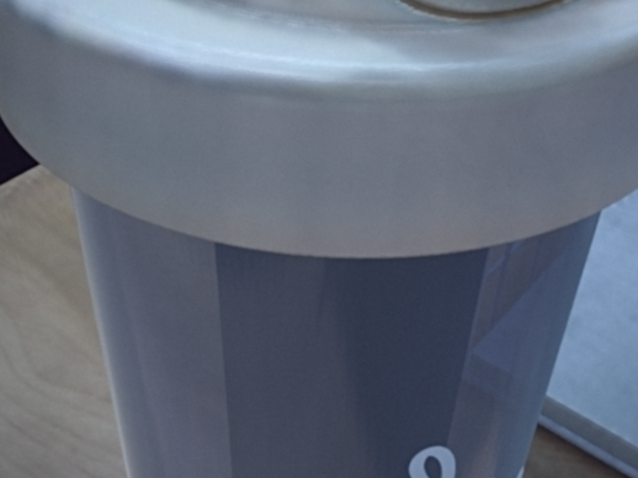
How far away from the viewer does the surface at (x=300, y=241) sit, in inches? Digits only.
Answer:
3.0
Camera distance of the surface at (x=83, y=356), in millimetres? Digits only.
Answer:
268
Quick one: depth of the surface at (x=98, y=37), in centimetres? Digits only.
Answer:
7.1
